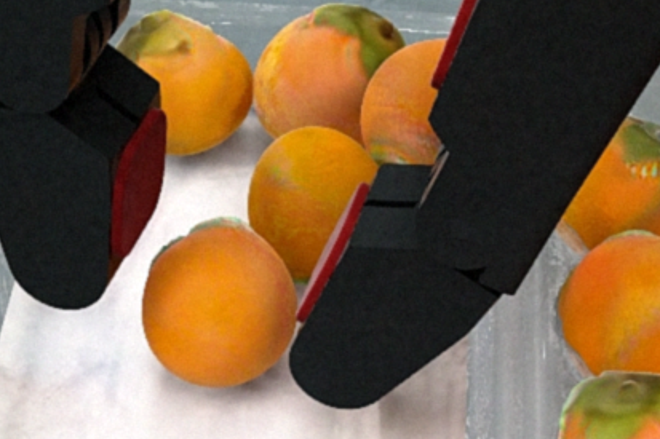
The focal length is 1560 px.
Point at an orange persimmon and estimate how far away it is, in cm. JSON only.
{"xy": [232, 273], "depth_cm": 39.0}
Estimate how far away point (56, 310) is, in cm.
43.4
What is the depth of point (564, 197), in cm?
33.1
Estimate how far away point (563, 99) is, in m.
0.317
